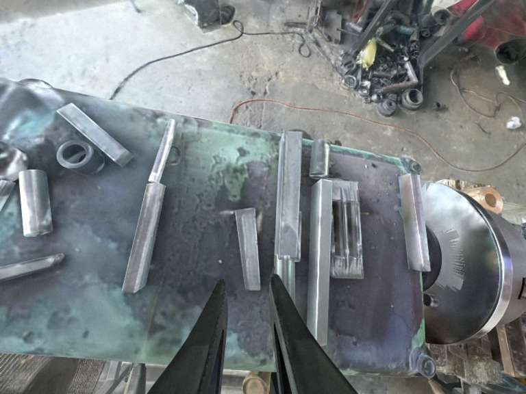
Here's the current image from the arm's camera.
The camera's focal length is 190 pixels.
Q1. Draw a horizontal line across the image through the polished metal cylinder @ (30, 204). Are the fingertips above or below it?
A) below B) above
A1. A

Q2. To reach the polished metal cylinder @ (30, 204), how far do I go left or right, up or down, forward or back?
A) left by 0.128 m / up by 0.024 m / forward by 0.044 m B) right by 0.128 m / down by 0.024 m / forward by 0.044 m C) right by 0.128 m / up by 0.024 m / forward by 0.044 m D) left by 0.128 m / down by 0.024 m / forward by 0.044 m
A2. A

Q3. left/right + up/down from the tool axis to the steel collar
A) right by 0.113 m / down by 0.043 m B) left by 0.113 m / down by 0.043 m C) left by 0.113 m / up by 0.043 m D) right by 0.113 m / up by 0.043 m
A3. C

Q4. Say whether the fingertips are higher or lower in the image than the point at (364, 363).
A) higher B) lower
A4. A

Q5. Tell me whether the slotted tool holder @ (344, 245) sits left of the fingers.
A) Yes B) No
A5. B

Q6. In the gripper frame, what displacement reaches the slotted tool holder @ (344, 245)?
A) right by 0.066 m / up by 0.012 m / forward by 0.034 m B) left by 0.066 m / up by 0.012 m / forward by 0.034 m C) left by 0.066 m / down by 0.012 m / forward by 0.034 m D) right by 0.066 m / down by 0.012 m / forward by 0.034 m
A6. D

